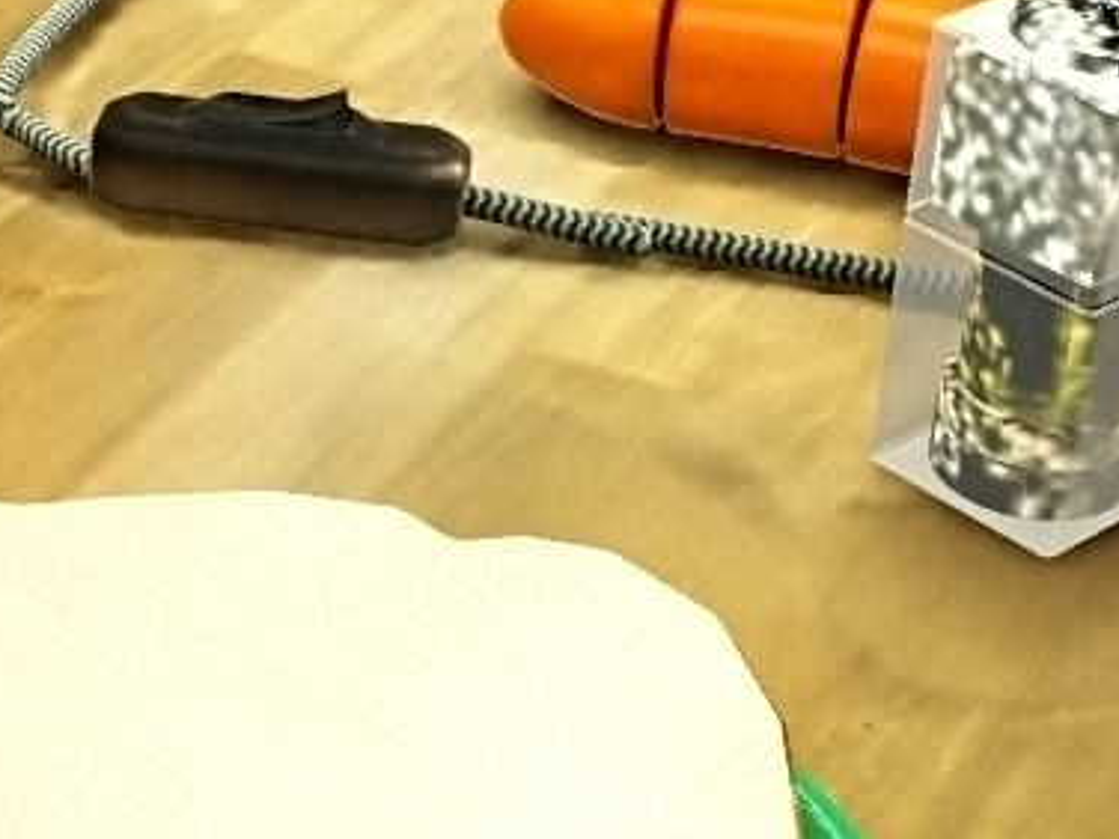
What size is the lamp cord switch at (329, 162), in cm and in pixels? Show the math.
Real span ≈ 6.4 cm
Opposite edges: (92, 134), (470, 180)
Span in pixels = √((470 - 92)² + (180 - 134)²) = 381 px
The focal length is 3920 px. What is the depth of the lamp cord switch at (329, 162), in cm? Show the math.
Depth = focal length × real span / span in pixels = 3920 × 6.4 / 381 = 65.8 cm
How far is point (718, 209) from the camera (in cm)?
69.4
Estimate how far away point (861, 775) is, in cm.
55.3
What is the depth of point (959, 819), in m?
0.55
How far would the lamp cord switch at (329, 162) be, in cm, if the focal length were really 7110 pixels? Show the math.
Depth = focal length × real span / span in pixels = 7110 × 6.4 / 381 = 119.4 cm
